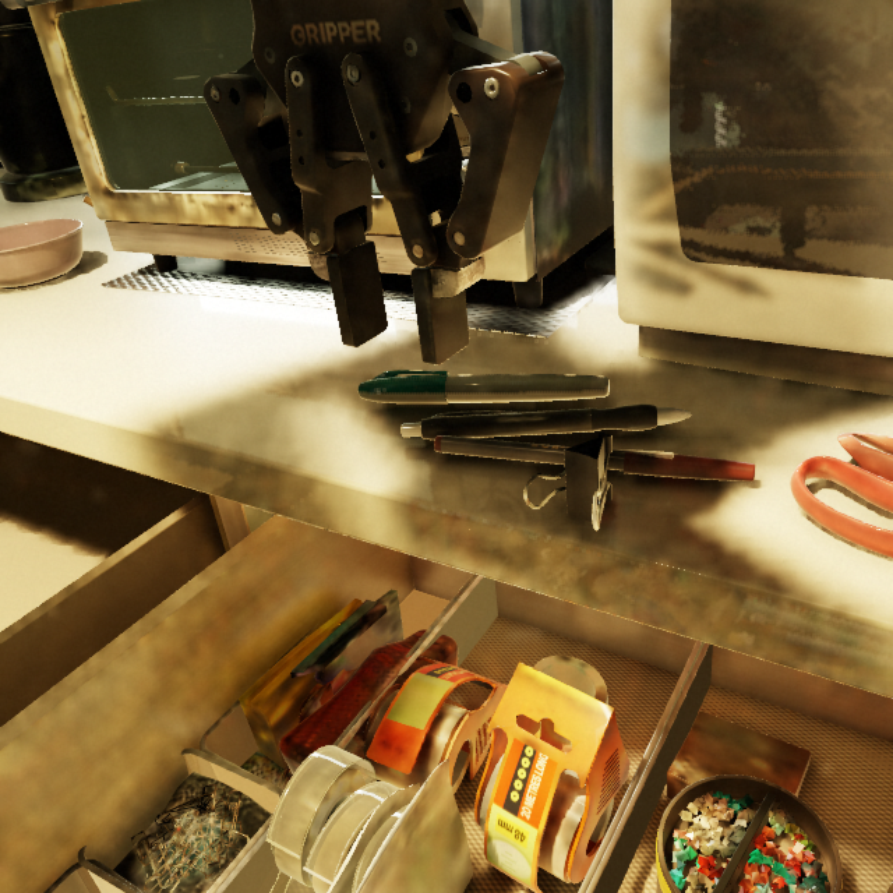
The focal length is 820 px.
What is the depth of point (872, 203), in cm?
36.3
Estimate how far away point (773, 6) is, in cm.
34.8
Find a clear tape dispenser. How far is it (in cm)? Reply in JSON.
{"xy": [409, 860], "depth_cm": 37.2}
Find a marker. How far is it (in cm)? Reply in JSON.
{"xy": [589, 385], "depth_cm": 42.4}
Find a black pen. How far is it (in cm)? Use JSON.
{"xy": [585, 422], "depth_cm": 40.2}
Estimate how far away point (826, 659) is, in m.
0.296
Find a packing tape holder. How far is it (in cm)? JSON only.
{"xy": [536, 815], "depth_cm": 38.5}
